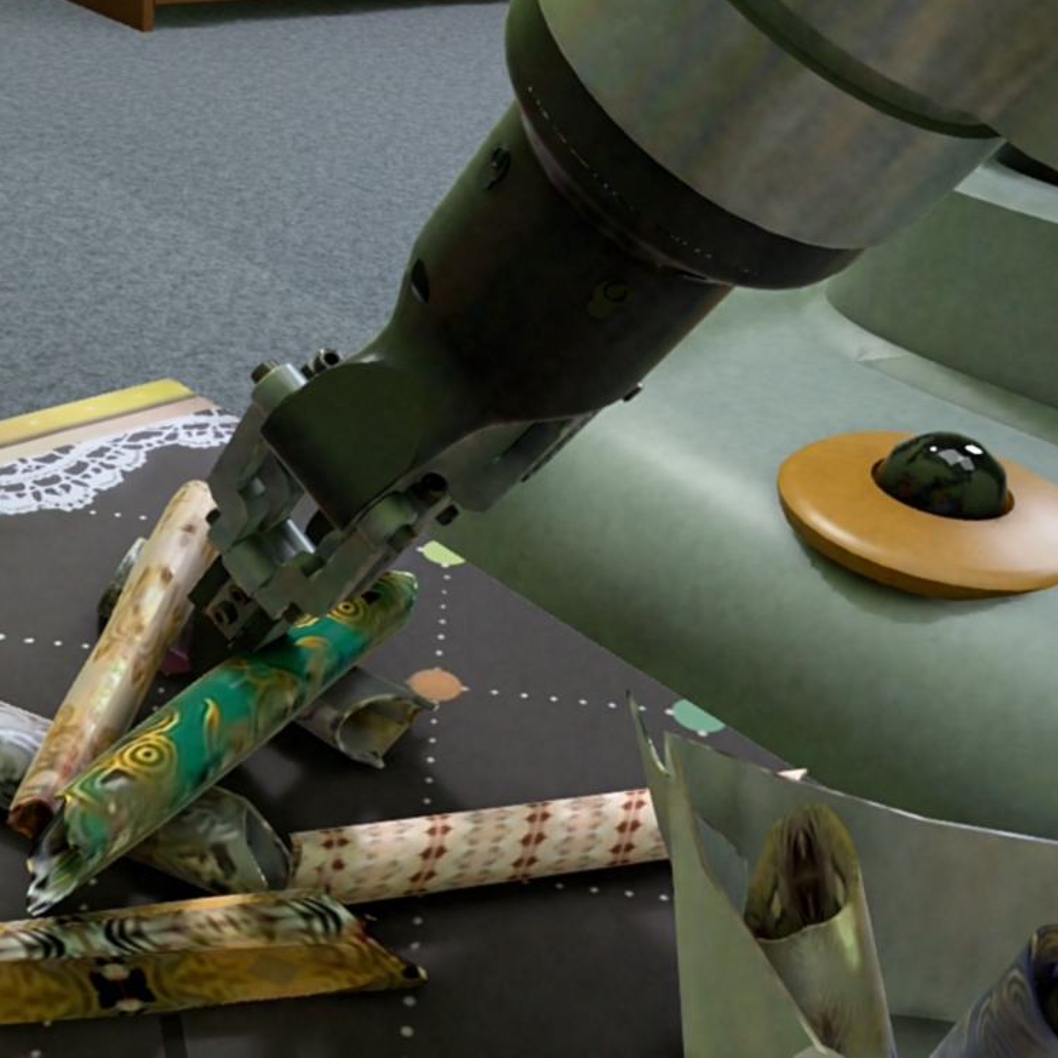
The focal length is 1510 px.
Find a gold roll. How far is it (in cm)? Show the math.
Location: (147, 967)
Edges: (168, 902), (179, 1009)
Apparent size = √((179 − 168)² + (1009 − 902)²) = 108 px
True size ≈ 2.0 cm
Distance from the camera = focal length × true size ÷ apparent size = 1510 × 2.0 ÷ 108 = 28.0 cm
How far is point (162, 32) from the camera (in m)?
2.12
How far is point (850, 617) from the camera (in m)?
0.45
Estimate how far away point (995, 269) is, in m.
0.53
